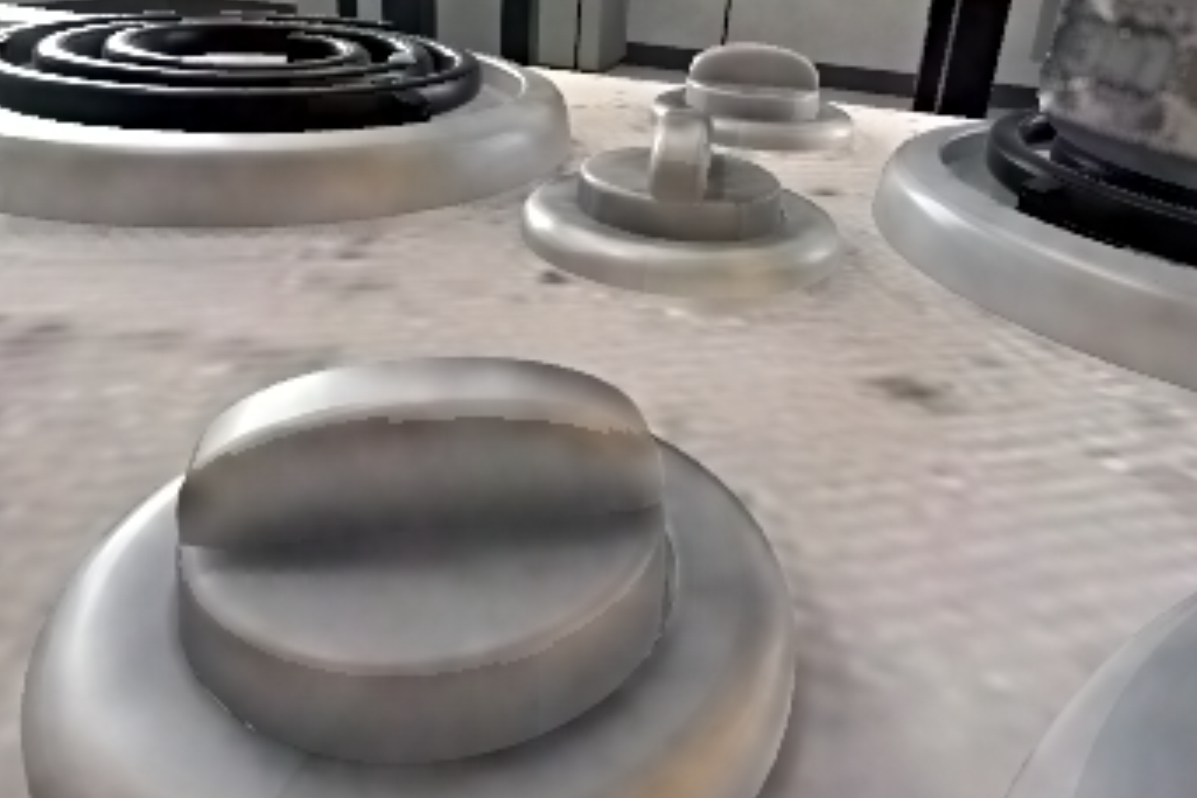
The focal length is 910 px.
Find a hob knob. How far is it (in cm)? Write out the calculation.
Position in the image: (463, 565)
Edges: (175, 560), (665, 560)
Apparent span = 665 - 175 = 490 px
Physical span: about 3.2 cm
Depth = focal length * physical span / apparent span = 910 * 3.2 / 490 = 5.9 cm
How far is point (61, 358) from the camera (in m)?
0.10
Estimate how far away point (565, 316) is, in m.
0.12
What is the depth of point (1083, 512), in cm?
9.1
